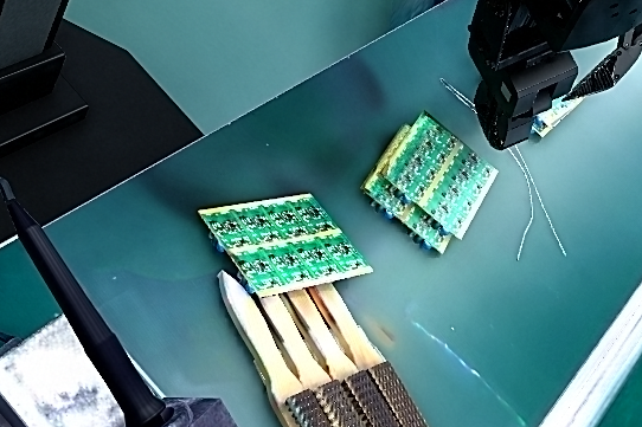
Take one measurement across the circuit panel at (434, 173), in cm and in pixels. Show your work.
Physical size ≈ 9.8 cm
Edge pixels: (399, 144), (477, 209)
Size in the image = √((477 − 399)² + (209 − 144)²) = 102 px
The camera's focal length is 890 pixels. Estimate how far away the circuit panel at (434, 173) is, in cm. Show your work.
Distance = focal length × physical size / size in the image = 890 × 9.8 / 102 = 85.5 cm
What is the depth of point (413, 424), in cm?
69.6
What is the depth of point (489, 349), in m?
0.809
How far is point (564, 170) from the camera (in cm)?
100.4
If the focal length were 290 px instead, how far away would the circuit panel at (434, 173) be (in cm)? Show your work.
Distance = focal length × physical size / size in the image = 290 × 9.8 / 102 = 27.9 cm
